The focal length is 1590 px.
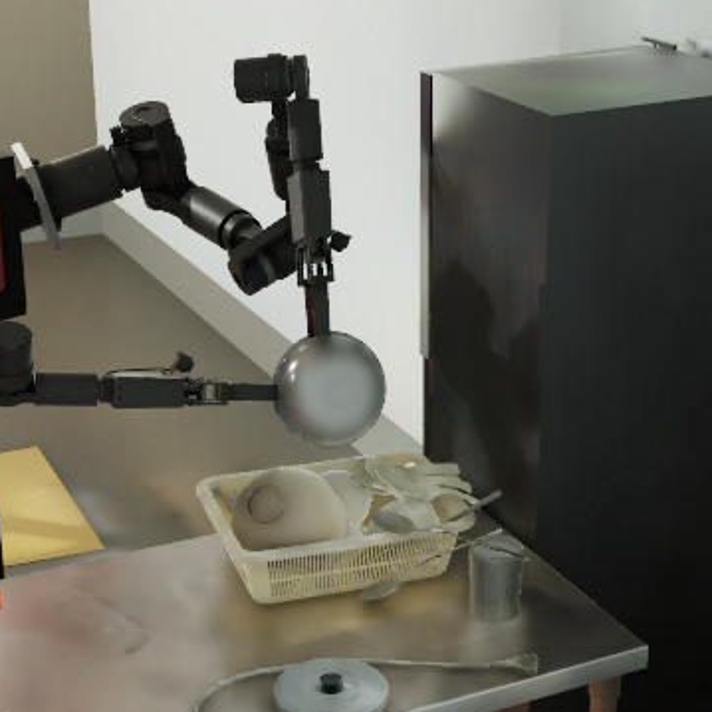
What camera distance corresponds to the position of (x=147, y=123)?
2.604 metres

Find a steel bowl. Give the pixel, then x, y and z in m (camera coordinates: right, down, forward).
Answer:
[318,369], at (-0.052, 0.019, 2.216)

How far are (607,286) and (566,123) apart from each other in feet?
0.905

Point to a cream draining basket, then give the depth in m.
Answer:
[258,578], 2.317 m

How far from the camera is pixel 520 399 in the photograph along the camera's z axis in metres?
2.484

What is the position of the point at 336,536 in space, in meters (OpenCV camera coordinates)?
(-0.029, 0.268, 2.355)

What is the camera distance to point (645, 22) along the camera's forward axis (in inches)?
113.59

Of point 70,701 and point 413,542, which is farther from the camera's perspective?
point 413,542

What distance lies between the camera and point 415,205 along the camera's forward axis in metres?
4.148

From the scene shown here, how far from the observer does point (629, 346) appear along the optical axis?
247.3cm

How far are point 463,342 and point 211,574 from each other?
1.853 feet

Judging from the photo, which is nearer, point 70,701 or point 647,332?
point 70,701

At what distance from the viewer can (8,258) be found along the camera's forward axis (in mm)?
2560

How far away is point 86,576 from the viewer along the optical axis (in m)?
2.432

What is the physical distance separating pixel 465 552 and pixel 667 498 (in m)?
0.372

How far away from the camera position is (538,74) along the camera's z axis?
2.527 meters

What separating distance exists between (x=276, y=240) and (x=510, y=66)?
49.1cm

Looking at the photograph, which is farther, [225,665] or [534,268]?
[534,268]

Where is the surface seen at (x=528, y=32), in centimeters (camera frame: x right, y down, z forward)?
(38.2, -71.4, 352.5)
